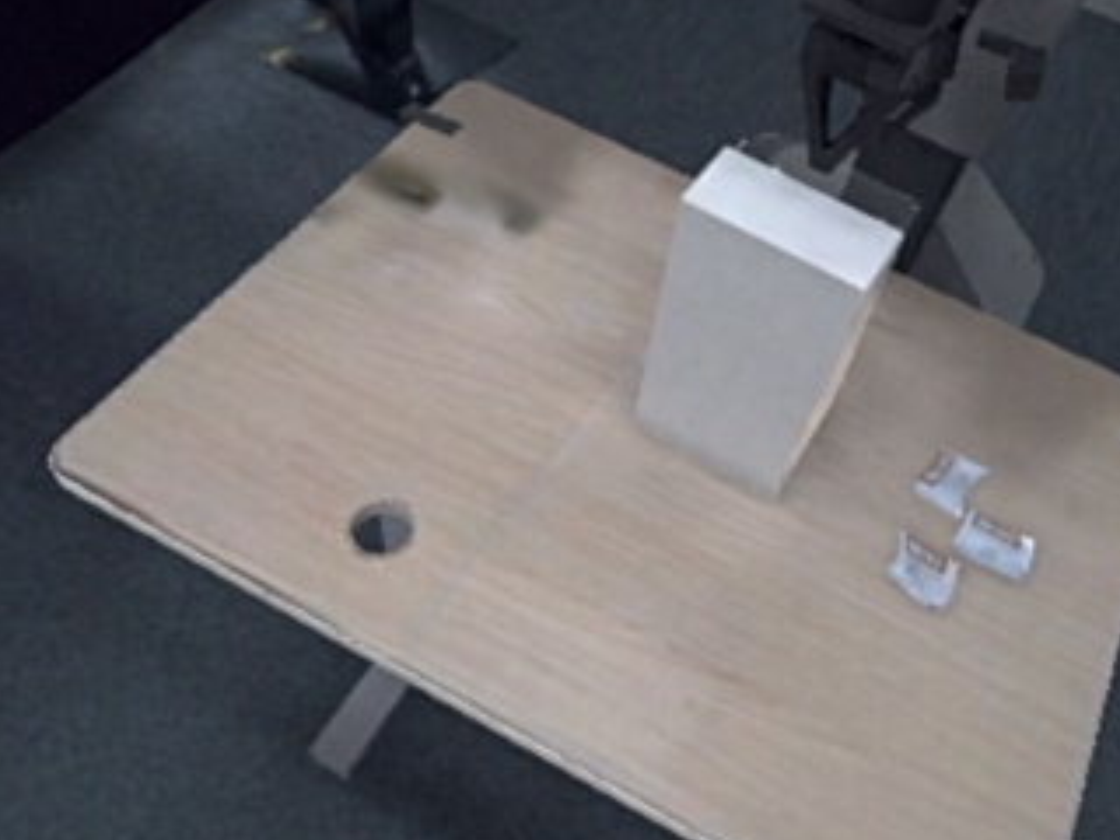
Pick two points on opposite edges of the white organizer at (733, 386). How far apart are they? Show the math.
True size ≈ 15.3 cm
Edge pixels: (665, 266), (853, 352)
Size in pixels = √((853 - 665)² + (352 - 266)²) = 207 px
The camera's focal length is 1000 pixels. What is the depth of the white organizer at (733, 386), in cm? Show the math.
Depth = focal length × true size / size in pixels = 1000 × 15.3 / 207 = 73.9 cm
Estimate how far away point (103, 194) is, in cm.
187.2
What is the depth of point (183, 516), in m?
0.751
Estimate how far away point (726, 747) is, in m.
0.715
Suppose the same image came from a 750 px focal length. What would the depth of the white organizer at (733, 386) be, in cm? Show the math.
Depth = focal length × true size / size in pixels = 750 × 15.3 / 207 = 55.4 cm
